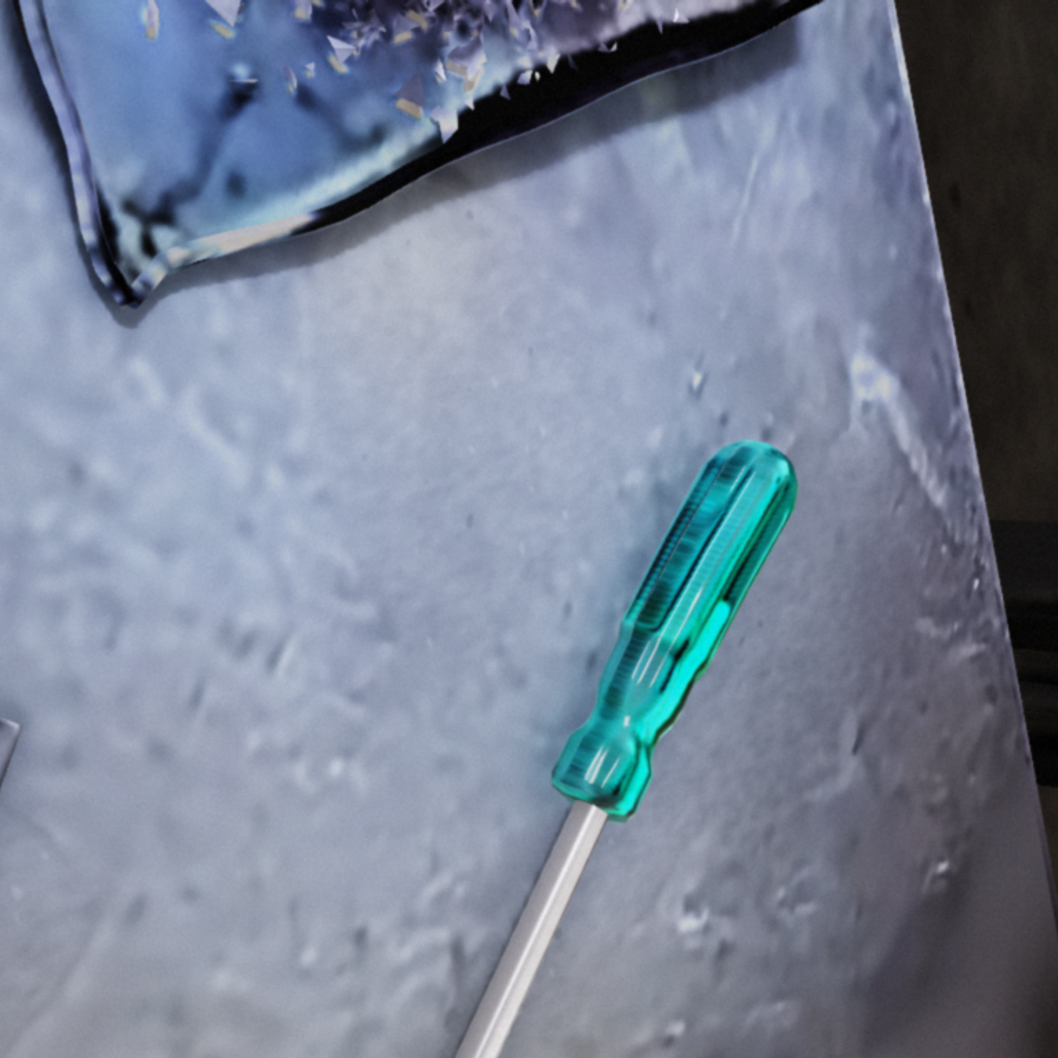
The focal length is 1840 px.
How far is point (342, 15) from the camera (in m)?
0.342
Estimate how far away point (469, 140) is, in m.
0.360
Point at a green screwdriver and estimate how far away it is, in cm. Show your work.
Location: (709, 588)
Endpoints: (560, 751), (643, 795)
Size in the image = √((643 − 560)² + (795 − 751)²) = 94 px
Actual size ≈ 2.0 cm
Distance = focal length × actual size ÷ size in the image = 1840 × 2.0 ÷ 94 = 39.1 cm
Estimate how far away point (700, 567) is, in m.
0.403
